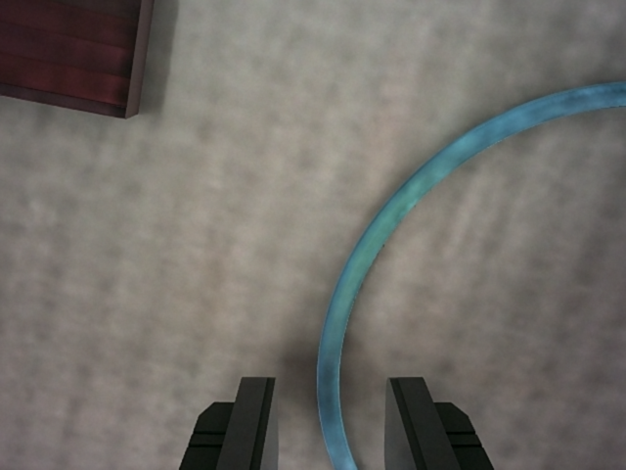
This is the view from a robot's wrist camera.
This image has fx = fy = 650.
How far does the camera sit from the point at x=136, y=112? (in inches) A rough figure will do.
=> 5
So which is further, the blue ring at x=330, y=427 or the point at x=8, y=52?
=> blue ring at x=330, y=427
If I'm looking through this camera, how far away is the point at x=56, y=46? (in inches) A rough figure will do.
=> 5
Please report the distance between the lens and the point at x=563, y=115. (in inches) A rough figure will do.
=> 5
Depth-wise, the point at x=321, y=350 or the point at x=70, y=90: which comes first?
=> point at x=70, y=90
How long would a straight line from the point at x=435, y=179 to the point at x=321, y=350 be? (in inches) A rough figure will do.
=> 2
Kindly provide the distance between the blue ring at x=330, y=427 and the point at x=56, y=46. (in inches) A rough figure will do.
=> 4
